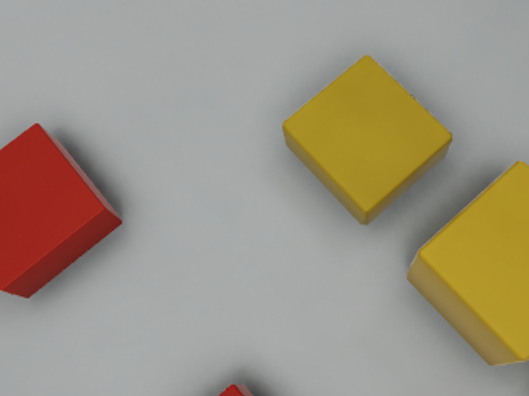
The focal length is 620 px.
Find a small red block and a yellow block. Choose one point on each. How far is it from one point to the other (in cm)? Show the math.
Small red block: pixel (58, 217), depth ≈ 14.3 cm
Yellow block: pixel (387, 129), depth ≈ 14.4 cm
Offset in the image plane ≈ 7.8 cm
Depth offset = 14.4 - 14.3 = 0.1 cm
Straight-line distance = √(offset in the image plane² + depth offset²) = √(7.8² + 0.1²) = 7.8 cm
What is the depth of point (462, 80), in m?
0.16
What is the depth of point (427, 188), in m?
0.15
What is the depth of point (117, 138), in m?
0.16
